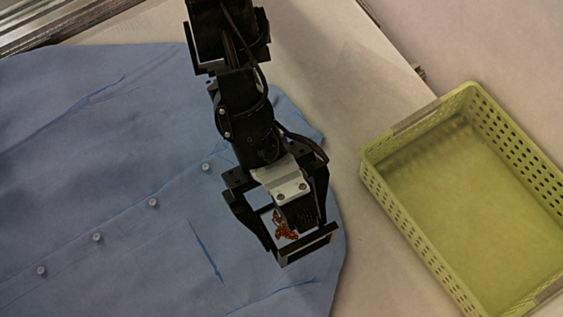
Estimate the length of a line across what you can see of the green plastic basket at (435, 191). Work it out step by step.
Actual size: about 28.7 cm
Edge pixels: (413, 112), (551, 294)
Size in pixels = sqrt((551 - 413)^2 + (294 - 112)^2) = 228 px
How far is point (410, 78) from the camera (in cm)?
91.0
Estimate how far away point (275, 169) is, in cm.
60.4
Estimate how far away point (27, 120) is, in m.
0.883
